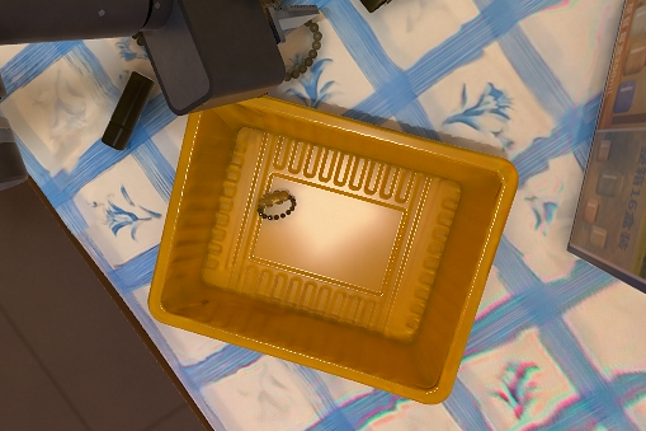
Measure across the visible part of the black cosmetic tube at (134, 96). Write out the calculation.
Actual span ≈ 5.2 cm
Opposite edges: (121, 125), (144, 75)
Apparent span = √((144 − 121)² + (125 − 75)²) = 55 px
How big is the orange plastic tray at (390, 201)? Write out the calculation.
Actual span ≈ 27.6 cm
Opposite edges: (171, 190), (484, 287)
Apparent span = √((484 − 171)² + (287 − 190)²) = 328 px
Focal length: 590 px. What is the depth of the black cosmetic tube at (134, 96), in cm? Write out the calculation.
Depth = focal length × actual span ÷ apparent span = 590 × 5.2 ÷ 55 = 55.8 cm
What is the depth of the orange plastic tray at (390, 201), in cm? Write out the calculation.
Depth = focal length × actual span ÷ apparent span = 590 × 27.6 ÷ 328 = 49.6 cm
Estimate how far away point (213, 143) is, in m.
0.53
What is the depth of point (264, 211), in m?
0.57
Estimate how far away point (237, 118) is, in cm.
54.4
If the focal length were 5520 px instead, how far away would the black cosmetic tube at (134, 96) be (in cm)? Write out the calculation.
Depth = focal length × actual span ÷ apparent span = 5520 × 5.2 ÷ 55 = 521.9 cm
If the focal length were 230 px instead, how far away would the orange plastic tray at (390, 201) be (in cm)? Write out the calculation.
Depth = focal length × actual span ÷ apparent span = 230 × 27.6 ÷ 328 = 19.4 cm
